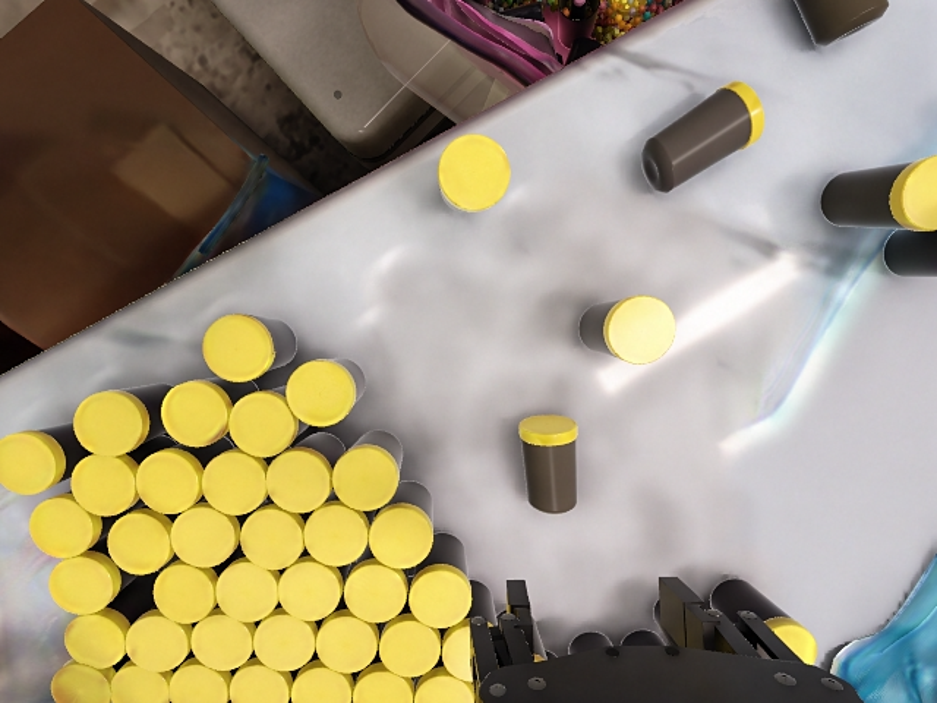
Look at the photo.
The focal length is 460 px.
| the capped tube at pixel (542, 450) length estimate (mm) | 55 |
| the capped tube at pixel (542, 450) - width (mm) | 29 |
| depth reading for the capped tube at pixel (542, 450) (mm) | 243 |
